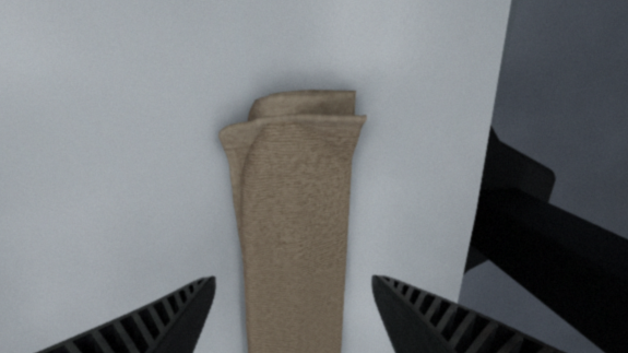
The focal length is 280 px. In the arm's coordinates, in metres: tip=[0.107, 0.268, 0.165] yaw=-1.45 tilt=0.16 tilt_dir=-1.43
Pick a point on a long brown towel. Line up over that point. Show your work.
Long brown towel: at (297, 349)
Going straight down, the gripper lands at: (269, 161)
Offset right in the picture ~ 0.020 m
Offset up in the picture ~ -0.174 m
Picture right, in the arm's axes = (cos(yaw), sin(yaw)) = (cos(-1.45), sin(-1.45)) = (0.121, -0.993)
Picture up, in the arm's axes = (-sin(yaw), cos(yaw)) = (0.993, 0.121)
Move = offset right * picture right + offset up * picture up = 0.020 * (0.121, -0.993) + (-0.174) * (0.993, 0.121) = (-0.170, -0.041) m
Goal = tip + move = (0.107, 0.268) + (-0.170, -0.041) = (-0.063, 0.227) m
Length of the move = sqrt((-0.170)**2 + (-0.041)**2) = 0.175 m
Already lined up (within 0.02 m)? 0.175 >= 0.02, so no
